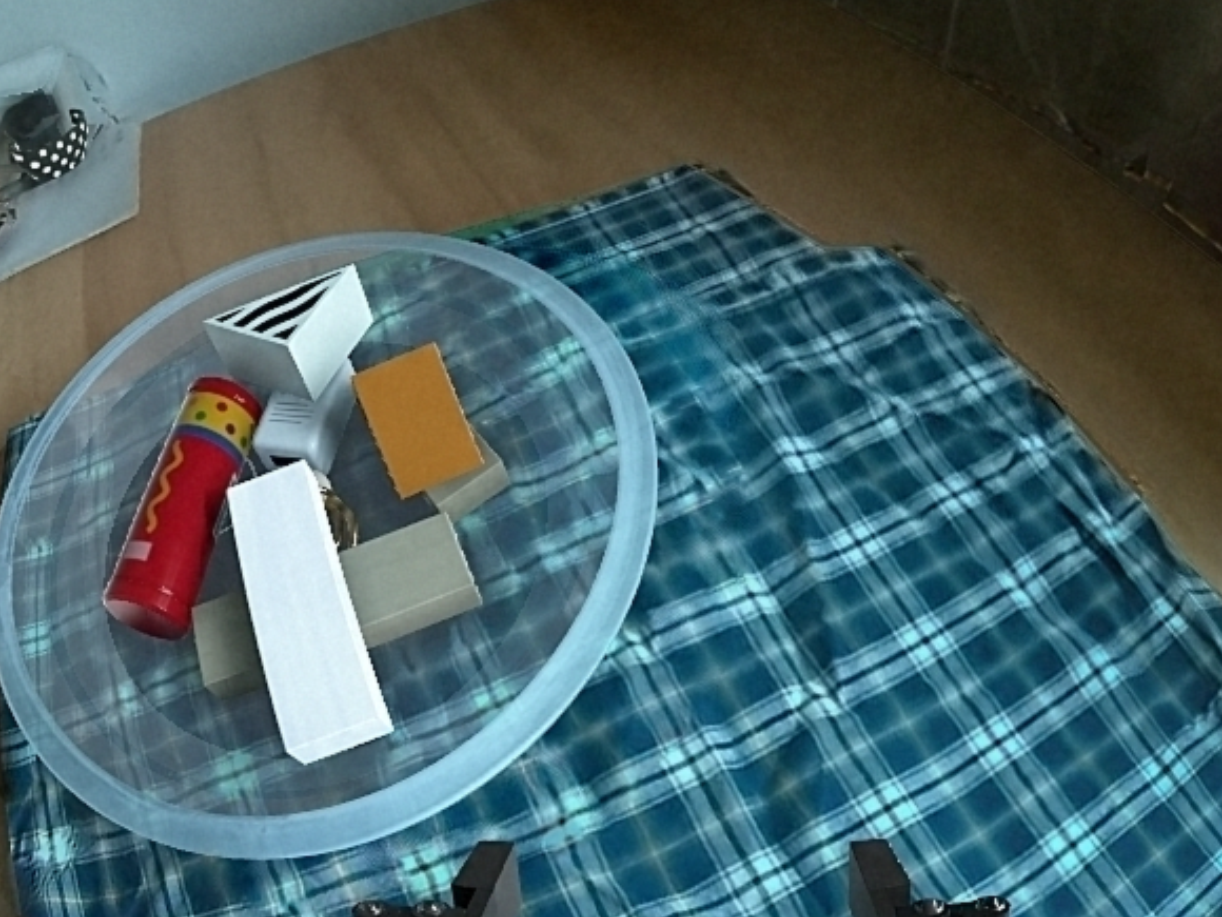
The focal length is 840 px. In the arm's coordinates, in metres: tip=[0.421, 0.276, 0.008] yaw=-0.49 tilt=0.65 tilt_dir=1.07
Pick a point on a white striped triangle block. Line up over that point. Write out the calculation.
White striped triangle block: pixel (281, 348)
Going straight down, the gripper lands at: (684, 910)
Offset right in the picture ~ -0.131 m
Offset up in the picture ~ 0.150 m
Picture right, in the arm's axes = (cos(yaw), sin(yaw)) = (cos(-0.49), sin(-0.49)) = (0.882, -0.471)
Picture up, in the arm's axes = (-sin(yaw), cos(yaw)) = (0.471, 0.882)
Move = offset right * picture right + offset up * picture up = -0.131 * (0.882, -0.471) + 0.150 * (0.471, 0.882) = (-0.045, 0.194) m
New position = tip + move = (0.421, 0.276) + (-0.045, 0.194) = (0.376, 0.470) m
Length of the move = sqrt((-0.045)**2 + 0.194**2) = 0.199 m
Lined up before the move (within 0.02 m)? 0.199 >= 0.02, so no
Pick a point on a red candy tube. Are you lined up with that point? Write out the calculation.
Red candy tube: pixel (154, 606)
Going straight down, the gripper lands at: (684, 910)
Offset right in the picture ~ -0.156 m
Offset up in the picture ~ 0.064 m
Picture right, in the arm's axes = (cos(yaw), sin(yaw)) = (cos(-0.49), sin(-0.49)) = (0.882, -0.471)
Picture up, in the arm's axes = (-sin(yaw), cos(yaw)) = (0.471, 0.882)
Move = offset right * picture right + offset up * picture up = -0.156 * (0.882, -0.471) + 0.064 * (0.471, 0.882) = (-0.107, 0.130) m
New position = tip + move = (0.421, 0.276) + (-0.107, 0.130) = (0.314, 0.406) m
Length of the move = sqrt((-0.107)**2 + 0.130**2) = 0.168 m
Lined up (within 0.02 m)? 0.168 >= 0.02, so no
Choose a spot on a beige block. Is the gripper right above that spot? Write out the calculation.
Beige block: pixel (386, 599)
Going straight down, the gripper lands at: (684, 910)
Offset right in the picture ~ -0.086 m
Offset up in the picture ~ 0.080 m
Picture right, in the arm's axes = (cos(yaw), sin(yaw)) = (cos(-0.49), sin(-0.49)) = (0.882, -0.471)
Picture up, in the arm's axes = (-sin(yaw), cos(yaw)) = (0.471, 0.882)
Move = offset right * picture right + offset up * picture up = -0.086 * (0.882, -0.471) + 0.080 * (0.471, 0.882) = (-0.038, 0.111) m
New position = tip + move = (0.421, 0.276) + (-0.038, 0.111) = (0.383, 0.387) m
Length of the move = sqrt((-0.038)**2 + 0.111**2) = 0.117 m
Lined up (within 0.02 m)? 0.117 >= 0.02, so no
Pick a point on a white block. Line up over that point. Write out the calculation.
White block: pixel (344, 690)
Going straight down, the gripper lands at: (684, 910)
Offset right in the picture ~ -0.088 m
Offset up in the picture ~ 0.047 m
Picture right, in the arm's axes = (cos(yaw), sin(yaw)) = (cos(-0.49), sin(-0.49)) = (0.882, -0.471)
Picture up, in the arm's axes = (-sin(yaw), cos(yaw)) = (0.471, 0.882)
Move = offset right * picture right + offset up * picture up = -0.088 * (0.882, -0.471) + 0.047 * (0.471, 0.882) = (-0.055, 0.083) m
New position = tip + move = (0.421, 0.276) + (-0.055, 0.083) = (0.366, 0.359) m
Length of the move = sqrt((-0.055)**2 + 0.083**2) = 0.100 m
Lined up before the move (within 0.02 m)? 0.100 >= 0.02, so no
